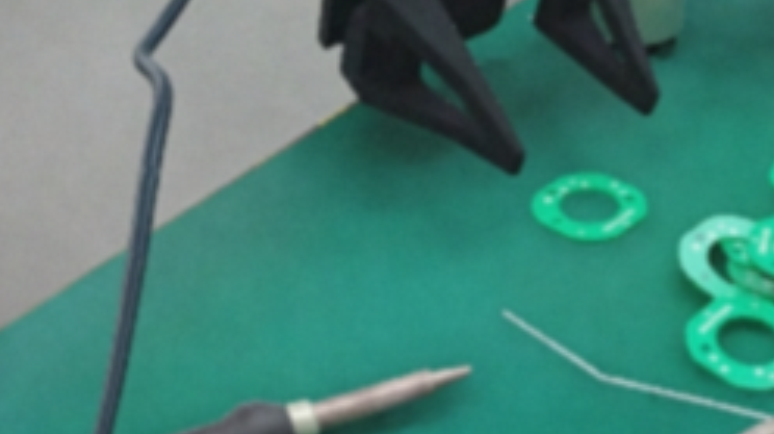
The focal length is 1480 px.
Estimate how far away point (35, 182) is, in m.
1.864
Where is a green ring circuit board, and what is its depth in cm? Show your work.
Pixel: (594, 232)
Edges: (530, 207), (646, 207)
Size in the image = 646 - 530 = 116 px
Actual size ≈ 4.3 cm
Depth = focal length · actual size / size in the image = 1480 · 4.3 / 116 = 54.9 cm
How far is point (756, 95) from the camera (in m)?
0.627
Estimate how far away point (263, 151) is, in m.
1.928
